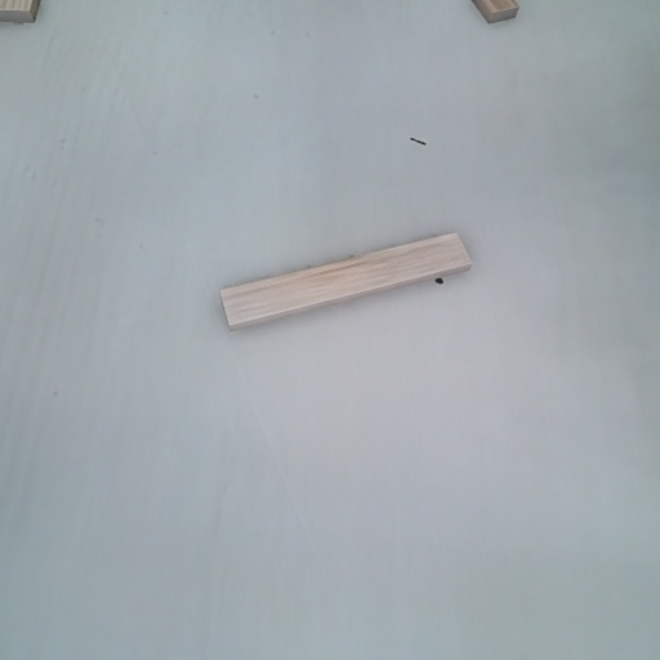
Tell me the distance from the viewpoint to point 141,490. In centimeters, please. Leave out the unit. 22.1
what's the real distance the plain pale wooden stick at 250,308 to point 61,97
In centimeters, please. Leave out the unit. 15.7
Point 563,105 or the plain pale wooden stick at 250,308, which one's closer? plain pale wooden stick at 250,308
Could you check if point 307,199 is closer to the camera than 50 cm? yes
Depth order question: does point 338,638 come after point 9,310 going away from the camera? no
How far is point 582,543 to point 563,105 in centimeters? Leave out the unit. 22.1
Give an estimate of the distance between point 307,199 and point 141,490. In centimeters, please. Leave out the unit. 14.7
